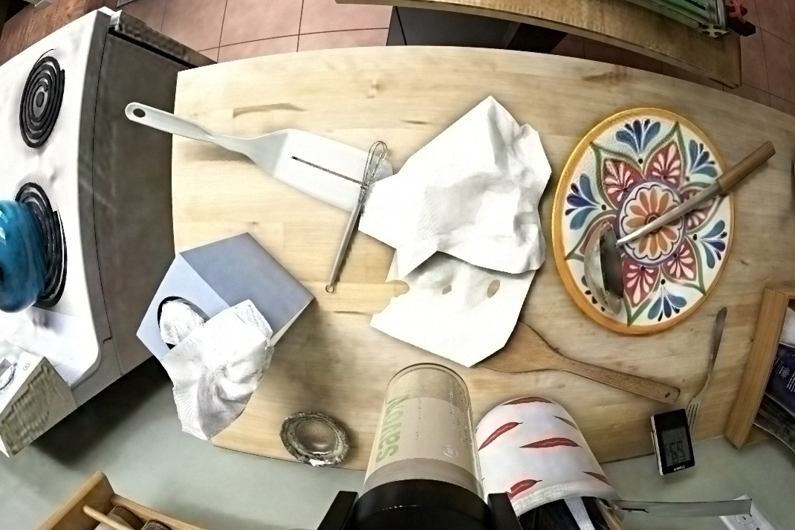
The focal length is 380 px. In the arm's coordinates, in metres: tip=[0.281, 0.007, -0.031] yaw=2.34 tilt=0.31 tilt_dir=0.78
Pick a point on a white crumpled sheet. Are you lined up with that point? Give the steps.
White crumpled sheet: pixel (475, 230)
Going straight down, the gripper lands at: (424, 433)
Gap right in the image ≈ 0.048 m
Gap up in the image ≈ 0.074 m
Image right, in the arm's axes = (cos(yaw), sin(yaw)) = (cos(2.34), sin(2.34)) = (-0.696, 0.718)
Image up, in the arm's axes = (-sin(yaw), cos(yaw)) = (-0.718, -0.696)
Move = gap right * image right + gap up * image up = 0.048 * (-0.696, 0.718) + 0.074 * (-0.718, -0.696) = (-0.087, -0.017) m
Goal = tip + move = (0.281, 0.007) + (-0.087, -0.017) = (0.194, -0.010) m
Distance to move = sqrt((-0.087)^2 + (-0.017)^2) = 0.089 m
Lined up (within 0.02 m)? 0.089 >= 0.02, so no
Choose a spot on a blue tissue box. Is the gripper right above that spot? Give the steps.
Blue tissue box: pixel (234, 299)
Going straight down, the gripper lands at: (424, 433)
Gap right in the image ≈ -0.165 m
Gap up in the image ≈ 0.027 m
Image right, in the arm's axes = (cos(yaw), sin(yaw)) = (cos(2.34), sin(2.34)) = (-0.696, 0.718)
Image up, in the arm's axes = (-sin(yaw), cos(yaw)) = (-0.718, -0.696)
Move = gap right * image right + gap up * image up = -0.165 * (-0.696, 0.718) + 0.027 * (-0.718, -0.696) = (0.095, -0.137) m
Goal = tip + move = (0.281, 0.007) + (0.095, -0.137) = (0.376, -0.130) m
Distance to move = sqrt(0.095^2 + (-0.137)^2) = 0.167 m
Lined up (within 0.02 m)? 0.167 >= 0.02, so no
